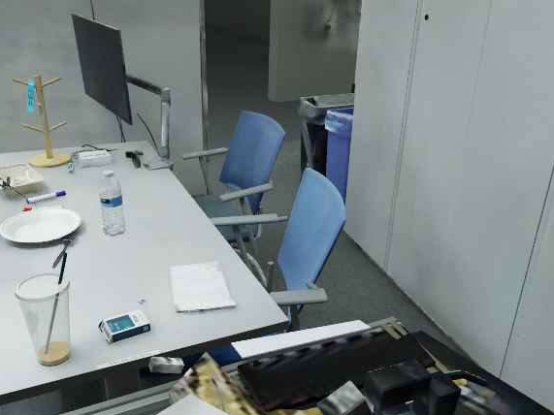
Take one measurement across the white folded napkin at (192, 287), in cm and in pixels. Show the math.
Actual size ≈ 13.2 cm
Edges: (172, 290), (226, 284)
Apparent size = √((226 − 172)² + (290 − 284)²) = 54 px
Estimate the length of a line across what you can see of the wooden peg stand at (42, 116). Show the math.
Actual size ≈ 36.0 cm
Edges: (37, 74), (49, 167)
Apparent size = √((49 − 37)² + (167 − 74)²) = 94 px
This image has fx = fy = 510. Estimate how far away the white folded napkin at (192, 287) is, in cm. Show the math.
Depth = focal length × actual size / apparent size = 510 × 13.2 / 54 = 124.7 cm
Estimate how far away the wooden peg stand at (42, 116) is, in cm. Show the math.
Depth = focal length × actual size / apparent size = 510 × 36.0 / 94 = 195.3 cm
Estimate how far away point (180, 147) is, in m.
3.116
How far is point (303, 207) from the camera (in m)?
1.722
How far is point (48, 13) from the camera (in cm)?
254.8
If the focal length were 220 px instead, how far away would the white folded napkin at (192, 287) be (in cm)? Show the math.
Depth = focal length × actual size / apparent size = 220 × 13.2 / 54 = 53.8 cm
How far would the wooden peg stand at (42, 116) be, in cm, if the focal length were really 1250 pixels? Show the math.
Depth = focal length × actual size / apparent size = 1250 × 36.0 / 94 = 478.7 cm
